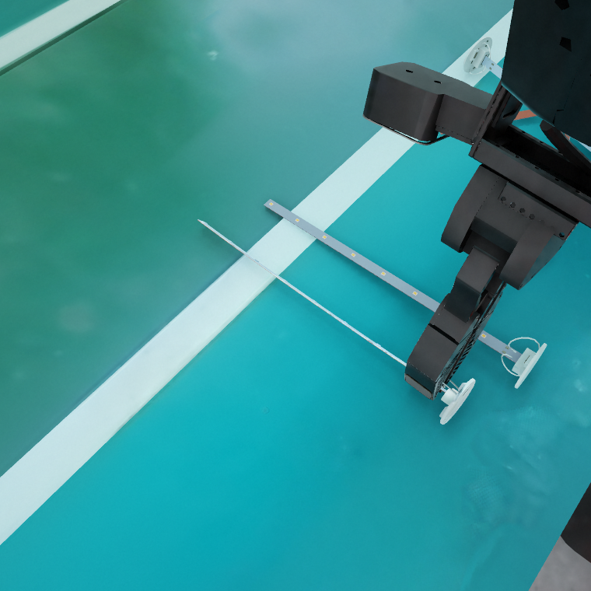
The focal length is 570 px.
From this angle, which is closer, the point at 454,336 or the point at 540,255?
the point at 540,255

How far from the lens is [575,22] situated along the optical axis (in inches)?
6.96

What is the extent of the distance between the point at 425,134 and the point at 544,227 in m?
0.08

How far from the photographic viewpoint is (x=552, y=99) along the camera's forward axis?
21.1cm

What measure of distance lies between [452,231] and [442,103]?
71 millimetres

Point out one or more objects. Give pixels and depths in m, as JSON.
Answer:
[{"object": "led strip", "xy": [463, 393], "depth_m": 0.408}]

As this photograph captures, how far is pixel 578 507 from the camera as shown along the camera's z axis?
0.88 meters

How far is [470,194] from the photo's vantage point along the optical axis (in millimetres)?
314

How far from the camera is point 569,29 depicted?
0.18m

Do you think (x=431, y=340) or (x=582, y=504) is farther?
(x=582, y=504)

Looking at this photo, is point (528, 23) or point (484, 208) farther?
point (484, 208)

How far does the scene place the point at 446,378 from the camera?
0.42 m

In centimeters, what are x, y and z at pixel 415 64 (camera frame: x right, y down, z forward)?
(7.7, -14.2, 35.2)

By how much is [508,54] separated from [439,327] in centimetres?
19.4

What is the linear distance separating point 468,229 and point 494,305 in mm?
92

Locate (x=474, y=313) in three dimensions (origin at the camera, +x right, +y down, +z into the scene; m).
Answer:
(0.118, 0.012, 0.359)

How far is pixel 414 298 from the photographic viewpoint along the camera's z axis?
481 mm

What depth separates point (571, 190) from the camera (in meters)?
0.28
